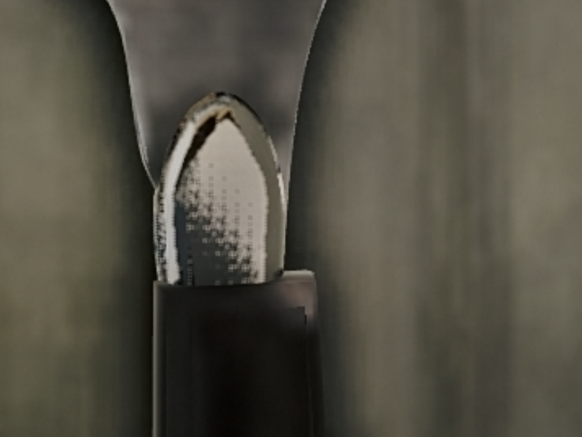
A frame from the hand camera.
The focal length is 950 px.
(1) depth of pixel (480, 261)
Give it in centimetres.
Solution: 8.3 cm from the camera.
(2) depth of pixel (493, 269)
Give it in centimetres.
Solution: 8.2 cm from the camera.
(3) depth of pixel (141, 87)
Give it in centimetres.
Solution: 7.3 cm from the camera.
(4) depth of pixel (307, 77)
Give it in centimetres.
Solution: 8.3 cm from the camera.
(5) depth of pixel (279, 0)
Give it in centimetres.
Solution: 7.5 cm from the camera.
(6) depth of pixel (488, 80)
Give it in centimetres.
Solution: 8.2 cm from the camera.
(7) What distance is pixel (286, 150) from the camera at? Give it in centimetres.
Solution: 7.5 cm or so.
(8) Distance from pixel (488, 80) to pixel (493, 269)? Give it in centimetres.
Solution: I'd say 1.6 cm.
